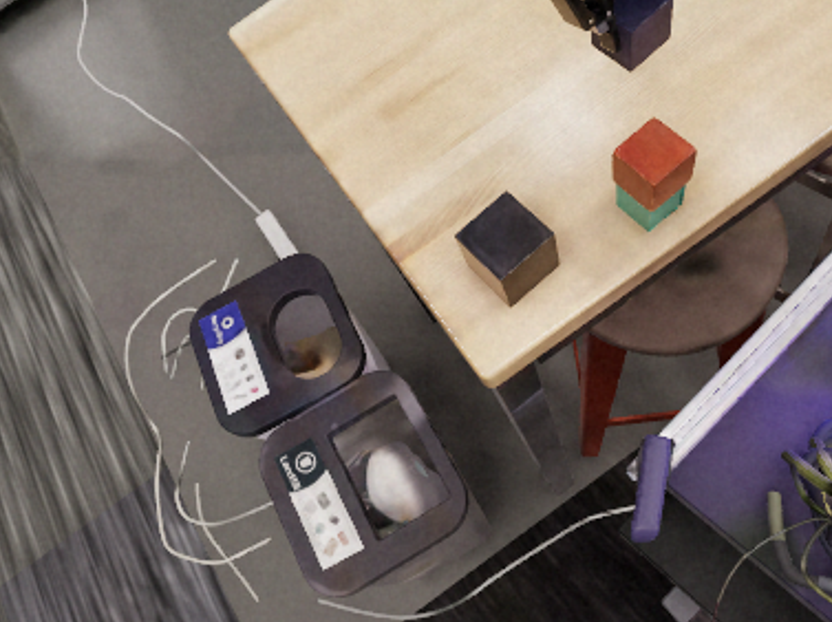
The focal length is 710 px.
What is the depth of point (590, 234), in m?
0.695
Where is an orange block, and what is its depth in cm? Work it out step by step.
Location: (647, 153)
Edges: (625, 191), (680, 137)
Apparent size = √((680 - 625)² + (191 - 137)²) = 77 px
True size ≈ 6.5 cm
Depth = focal length × true size / apparent size = 710 × 6.5 / 77 = 59.9 cm
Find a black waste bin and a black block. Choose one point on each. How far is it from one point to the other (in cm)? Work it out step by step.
Black waste bin: at (263, 336), depth ≈ 128.9 cm
Black block: at (526, 243), depth ≈ 63.2 cm
Offset across the image ≈ 40.6 cm
Depth offset = 128.9 - 63.2 = 65.7 cm
Straight-line distance = √(offset across the image² + depth offset²) = √(40.6² + 65.7²) = 77.2 cm
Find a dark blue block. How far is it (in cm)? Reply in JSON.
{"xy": [647, 12], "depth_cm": 58.7}
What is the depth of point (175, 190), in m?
2.166
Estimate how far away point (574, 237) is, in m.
0.698
